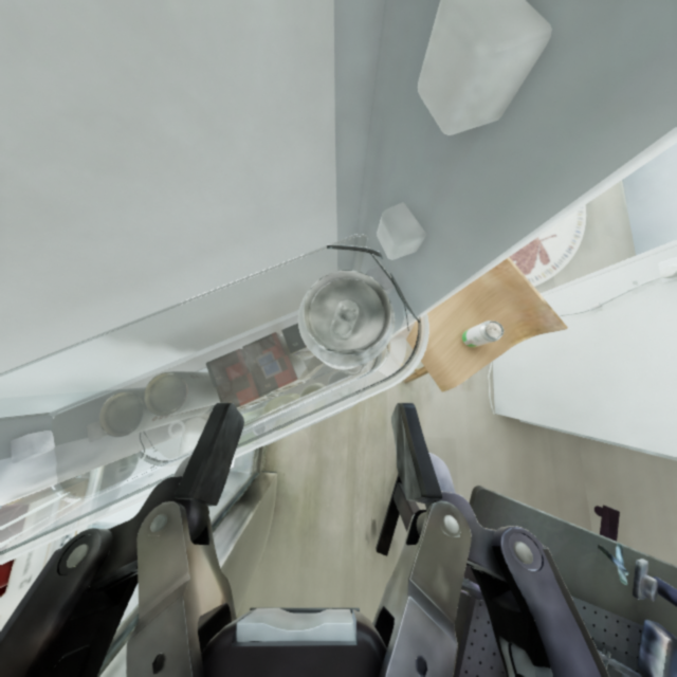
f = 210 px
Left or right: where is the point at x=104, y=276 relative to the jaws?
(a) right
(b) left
(b) left
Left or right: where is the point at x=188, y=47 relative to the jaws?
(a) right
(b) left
(b) left
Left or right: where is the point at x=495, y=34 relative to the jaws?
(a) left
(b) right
(b) right
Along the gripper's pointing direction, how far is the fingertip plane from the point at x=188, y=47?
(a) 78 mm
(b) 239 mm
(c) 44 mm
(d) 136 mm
(c) 44 mm
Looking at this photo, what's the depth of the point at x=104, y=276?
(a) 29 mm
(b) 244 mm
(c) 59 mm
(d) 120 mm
(d) 120 mm
